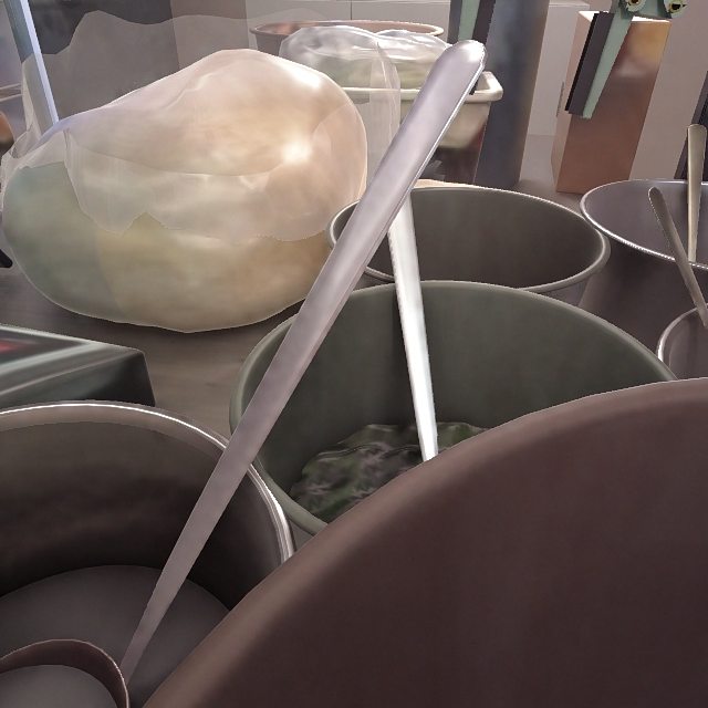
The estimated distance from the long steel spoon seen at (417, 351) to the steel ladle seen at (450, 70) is eleven centimetres.
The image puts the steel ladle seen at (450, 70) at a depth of thirteen centimetres.
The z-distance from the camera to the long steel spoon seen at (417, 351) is twenty-two centimetres.
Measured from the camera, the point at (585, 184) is one hundred forty centimetres away.
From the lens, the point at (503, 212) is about thirty-three centimetres away.
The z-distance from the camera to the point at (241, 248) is thirty-two centimetres.
